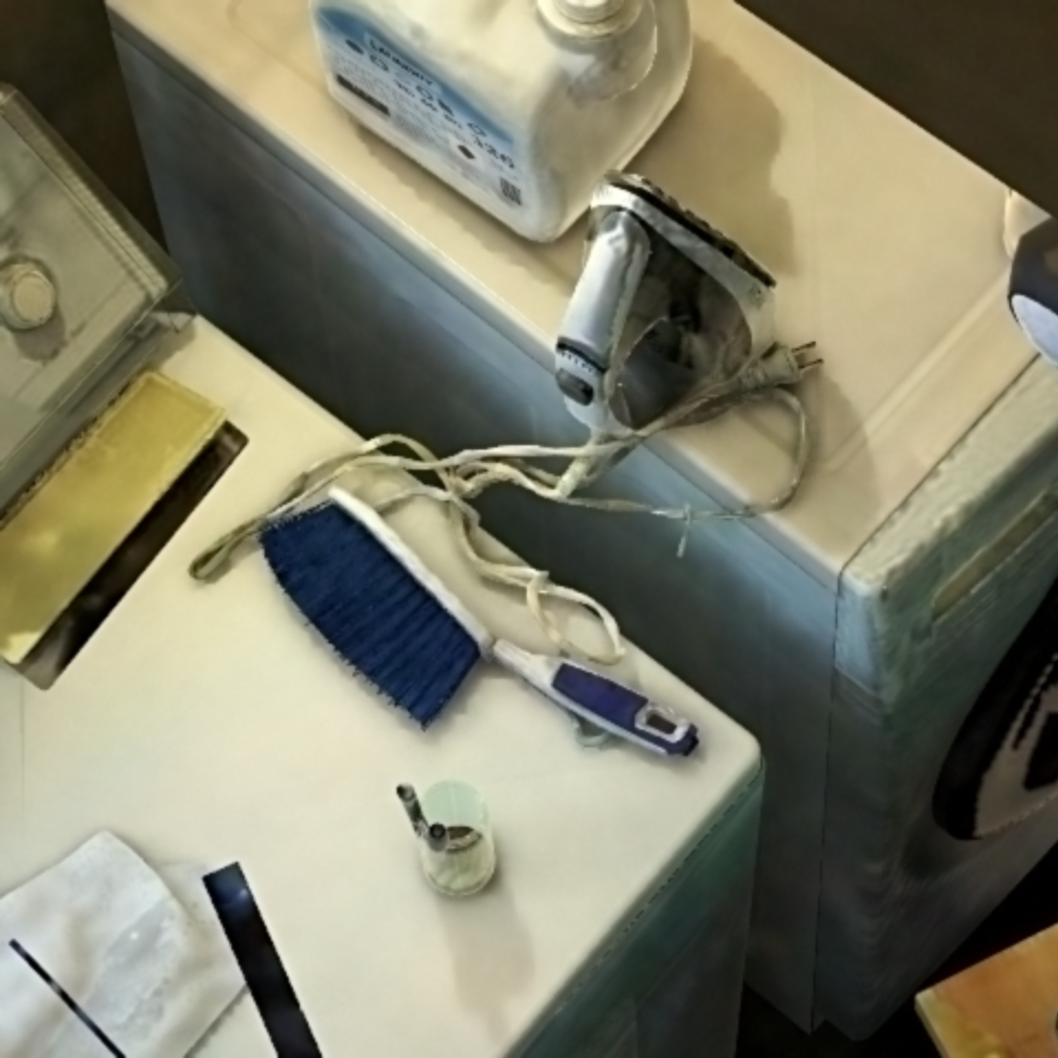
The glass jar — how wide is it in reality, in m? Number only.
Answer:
0.05
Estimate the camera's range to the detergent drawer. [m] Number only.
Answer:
2.77
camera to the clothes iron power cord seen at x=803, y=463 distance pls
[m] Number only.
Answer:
2.75
